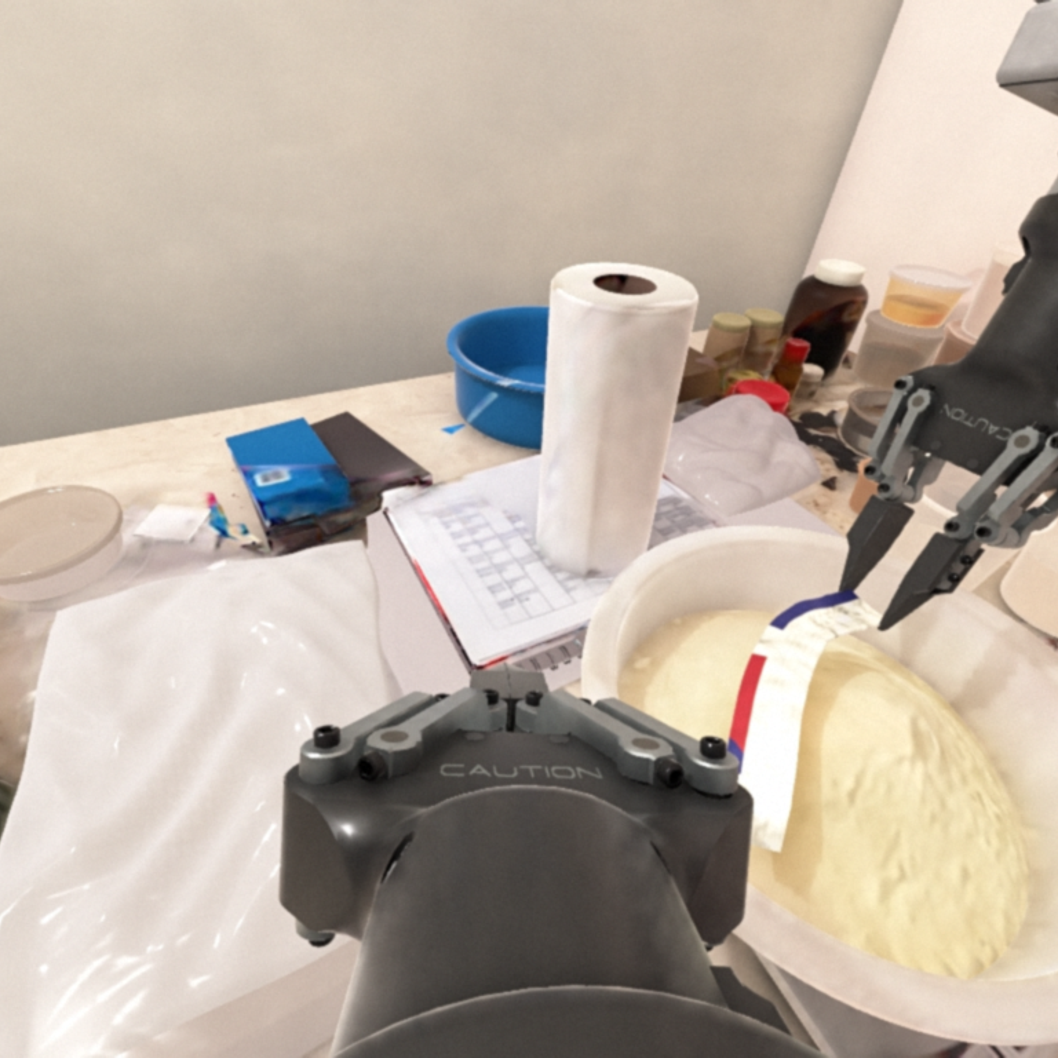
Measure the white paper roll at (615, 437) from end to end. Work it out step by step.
Real span: about 24.3 cm
Edge pixels: (607, 578), (626, 263)
Apparent span = sqrt((626 - 607)^2 + (578 - 263)^2) = 316 px
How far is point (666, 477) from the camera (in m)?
0.624
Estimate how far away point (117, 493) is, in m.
0.581
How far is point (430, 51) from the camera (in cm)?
71.6
